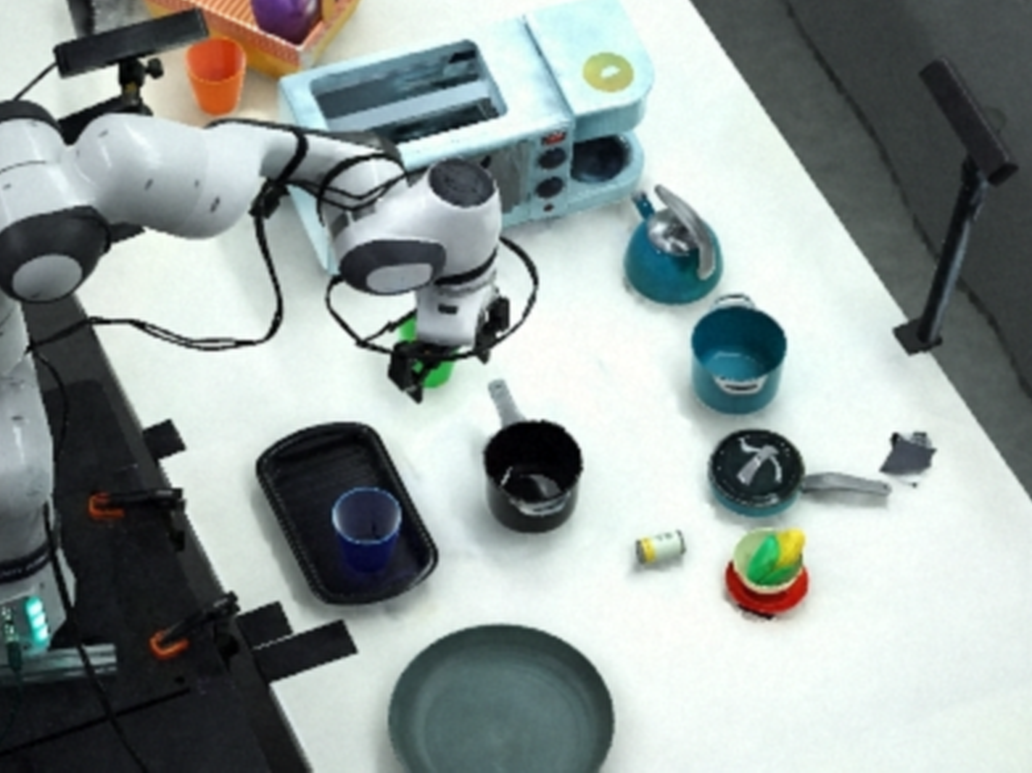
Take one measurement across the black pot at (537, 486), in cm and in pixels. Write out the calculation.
Physical size ~ 11.6 cm
Opposite edges: (483, 457), (582, 457)
Apparent size = 582 - 483 = 99 px
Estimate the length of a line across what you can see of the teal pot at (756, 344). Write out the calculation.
Physical size ~ 11.0 cm
Opposite edges: (691, 351), (783, 358)
Apparent size = sqrt((783 - 691)**2 + (358 - 351)**2) = 92 px
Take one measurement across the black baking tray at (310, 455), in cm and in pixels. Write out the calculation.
Physical size ~ 15.4 cm
Opposite edges: (287, 542), (403, 484)
Apparent size = sqrt((403 - 287)**2 + (542 - 484)**2) = 130 px
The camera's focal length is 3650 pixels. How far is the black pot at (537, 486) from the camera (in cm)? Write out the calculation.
Distance from the camera = focal length * physical size / apparent size = 3650 * 11.6 / 99 = 427.7 cm
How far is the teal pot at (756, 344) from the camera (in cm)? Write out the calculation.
Distance from the camera = focal length * physical size / apparent size = 3650 * 11.0 / 92 = 436.4 cm
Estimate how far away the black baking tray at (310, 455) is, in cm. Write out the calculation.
Distance from the camera = focal length * physical size / apparent size = 3650 * 15.4 / 130 = 432.4 cm
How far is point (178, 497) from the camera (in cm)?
419.0
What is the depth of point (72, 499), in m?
4.224
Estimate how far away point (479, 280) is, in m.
3.822
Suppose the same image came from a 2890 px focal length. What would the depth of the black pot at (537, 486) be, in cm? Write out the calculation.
Distance from the camera = focal length * physical size / apparent size = 2890 * 11.6 / 99 = 338.6 cm
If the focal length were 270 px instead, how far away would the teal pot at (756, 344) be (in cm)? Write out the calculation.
Distance from the camera = focal length * physical size / apparent size = 270 * 11.0 / 92 = 32.3 cm
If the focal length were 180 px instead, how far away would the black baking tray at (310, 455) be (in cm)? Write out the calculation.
Distance from the camera = focal length * physical size / apparent size = 180 * 15.4 / 130 = 21.3 cm
